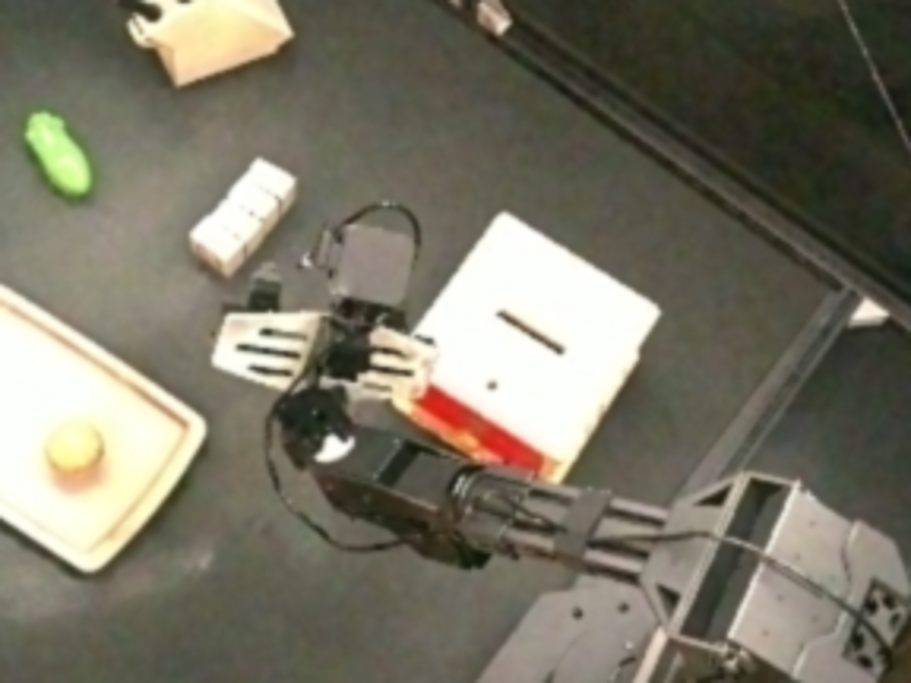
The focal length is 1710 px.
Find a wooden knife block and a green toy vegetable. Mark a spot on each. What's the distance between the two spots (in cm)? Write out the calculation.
Wooden knife block: at (235, 30), depth ≈ 141.8 cm
Green toy vegetable: at (74, 175), depth ≈ 137.6 cm
Gap across the image ≈ 17.0 cm
Depth gap = 141.8 − 137.6 = 4.2 cm
Distance = √(gap across the image² + depth gap²) = √(17.0² + 4.2²) = 17.5 cm
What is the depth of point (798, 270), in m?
1.49
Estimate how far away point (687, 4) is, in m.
1.34
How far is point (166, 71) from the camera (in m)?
1.46
